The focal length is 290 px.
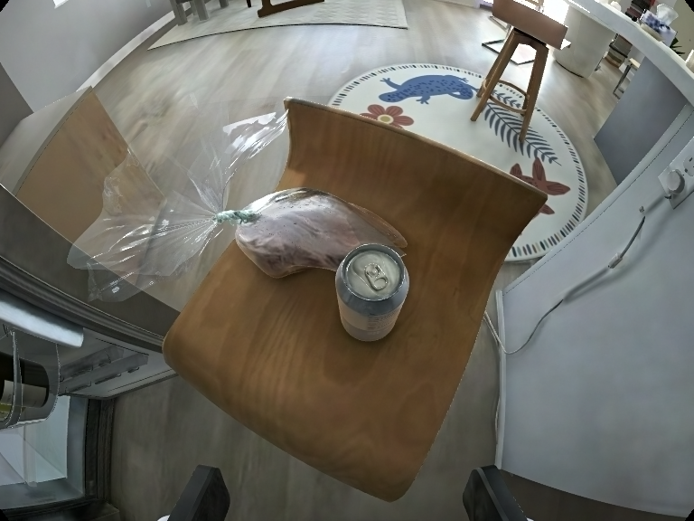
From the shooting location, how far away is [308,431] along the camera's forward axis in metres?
0.28

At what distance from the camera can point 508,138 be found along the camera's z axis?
1319 millimetres

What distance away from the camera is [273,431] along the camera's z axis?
0.29 metres

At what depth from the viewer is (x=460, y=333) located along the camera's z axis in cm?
33.2

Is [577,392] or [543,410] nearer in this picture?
[577,392]

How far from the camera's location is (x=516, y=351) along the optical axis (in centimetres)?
76.7

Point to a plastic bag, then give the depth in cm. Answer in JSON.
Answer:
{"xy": [278, 232], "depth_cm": 29.7}

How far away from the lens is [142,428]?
0.75 metres

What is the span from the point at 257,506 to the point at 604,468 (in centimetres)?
93.8

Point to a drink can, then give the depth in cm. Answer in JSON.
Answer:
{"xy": [361, 301], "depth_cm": 23.7}

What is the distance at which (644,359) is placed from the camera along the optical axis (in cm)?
30.3

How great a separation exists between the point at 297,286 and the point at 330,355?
98 mm

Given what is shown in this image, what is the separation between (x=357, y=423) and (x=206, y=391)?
190mm

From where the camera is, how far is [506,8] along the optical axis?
786mm

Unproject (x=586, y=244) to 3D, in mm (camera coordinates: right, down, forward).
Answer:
(551, -36, 520)

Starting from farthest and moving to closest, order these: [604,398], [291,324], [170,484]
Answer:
[170,484] > [604,398] > [291,324]

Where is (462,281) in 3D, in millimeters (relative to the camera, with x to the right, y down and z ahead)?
(153, 28, 368)

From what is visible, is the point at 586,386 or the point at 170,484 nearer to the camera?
the point at 586,386

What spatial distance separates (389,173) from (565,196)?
4.305 feet

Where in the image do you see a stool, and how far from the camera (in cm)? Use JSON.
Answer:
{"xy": [529, 29], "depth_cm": 79.5}
